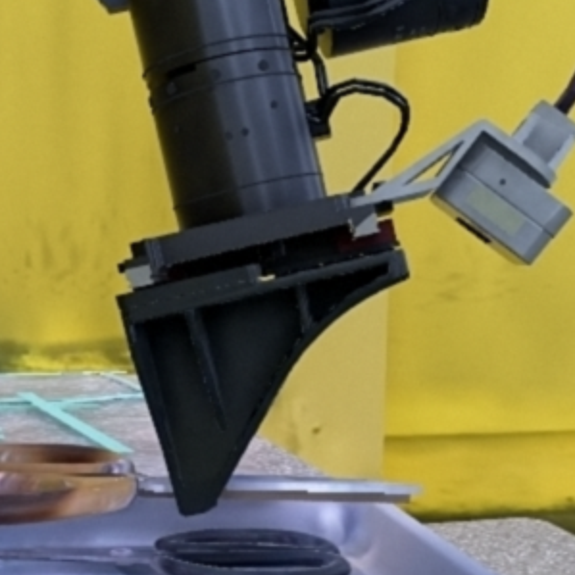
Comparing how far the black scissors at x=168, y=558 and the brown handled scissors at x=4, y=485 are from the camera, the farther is the black scissors.
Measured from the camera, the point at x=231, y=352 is thirty-eight centimetres away.
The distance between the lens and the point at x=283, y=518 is fifty-three centimetres.
